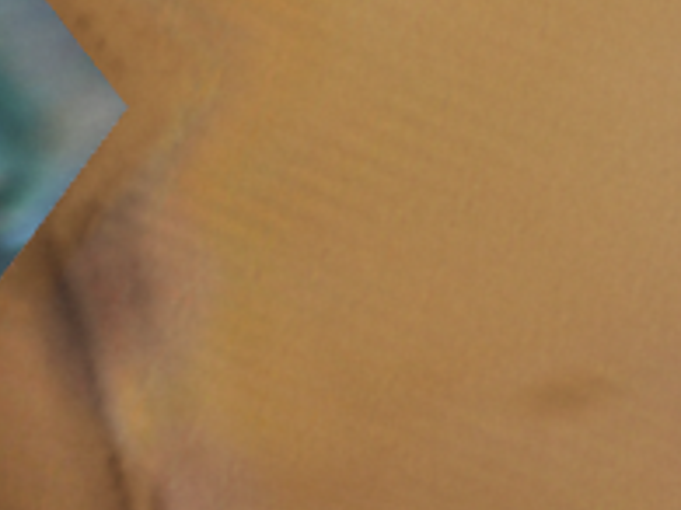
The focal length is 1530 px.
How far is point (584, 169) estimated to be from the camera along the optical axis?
13.4cm

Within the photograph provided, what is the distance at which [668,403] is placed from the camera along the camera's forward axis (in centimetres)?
13.7

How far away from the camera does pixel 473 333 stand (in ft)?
0.447

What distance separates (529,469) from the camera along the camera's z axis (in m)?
0.138

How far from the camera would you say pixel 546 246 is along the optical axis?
135 mm

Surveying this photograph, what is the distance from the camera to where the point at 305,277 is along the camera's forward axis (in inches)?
5.34

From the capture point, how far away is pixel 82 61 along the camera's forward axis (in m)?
0.131

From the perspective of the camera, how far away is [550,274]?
0.136 metres

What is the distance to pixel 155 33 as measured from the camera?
133mm
